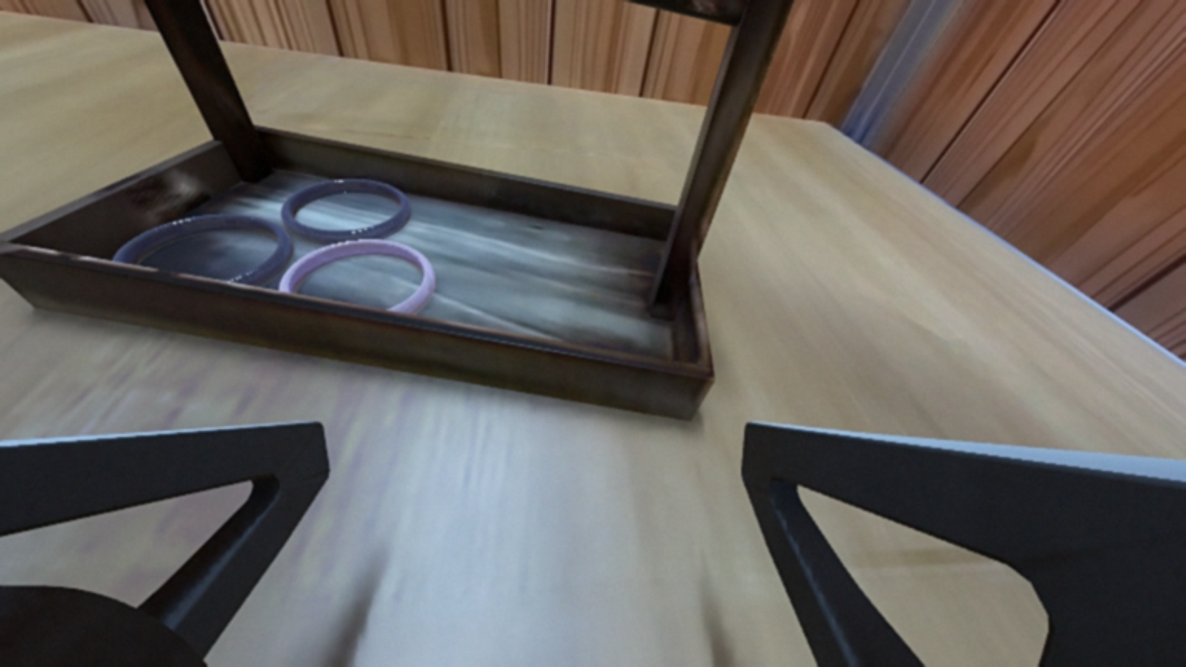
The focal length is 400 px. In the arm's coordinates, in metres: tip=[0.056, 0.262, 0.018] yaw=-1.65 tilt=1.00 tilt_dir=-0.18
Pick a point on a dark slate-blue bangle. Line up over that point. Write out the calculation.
Dark slate-blue bangle: pixel (323, 240)
Spot straight below the gripper: (526, 538)
Gap right in the picture ≈ -0.129 m
Gap up in the picture ≈ 0.144 m
Picture right, in the arm's axes = (cos(yaw), sin(yaw)) = (cos(-1.65), sin(-1.65)) = (-0.079, -0.997)
Picture up, in the arm's axes = (-sin(yaw), cos(yaw)) = (0.997, -0.079)
Move = gap right · picture right + gap up · picture up = -0.129 · (-0.079, -0.997) + 0.144 · (0.997, -0.079) = (0.154, 0.117) m
Target = tip + move = (0.056, 0.262) + (0.154, 0.117) = (0.210, 0.379) m
Distance to move = √(0.154² + 0.117²) = 0.193 m
Lined up before moving (within 0.02 m)? 0.193 ≥ 0.02, so no
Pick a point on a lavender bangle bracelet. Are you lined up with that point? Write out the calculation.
Lavender bangle bracelet: pixel (365, 247)
Spot straight below the gripper: (526, 538)
Gap right in the picture ≈ -0.105 m
Gap up in the picture ≈ 0.140 m
Picture right, in the arm's axes = (cos(yaw), sin(yaw)) = (cos(-1.65), sin(-1.65)) = (-0.079, -0.997)
Picture up, in the arm's axes = (-sin(yaw), cos(yaw)) = (0.997, -0.079)
Move = gap right · picture right + gap up · picture up = -0.105 · (-0.079, -0.997) + 0.140 · (0.997, -0.079) = (0.148, 0.094) m
Target = tip + move = (0.056, 0.262) + (0.148, 0.094) = (0.204, 0.356) m
Distance to move = √(0.148² + 0.094²) = 0.175 m
Lined up (within 0.02 m)? 0.175 ≥ 0.02, so no
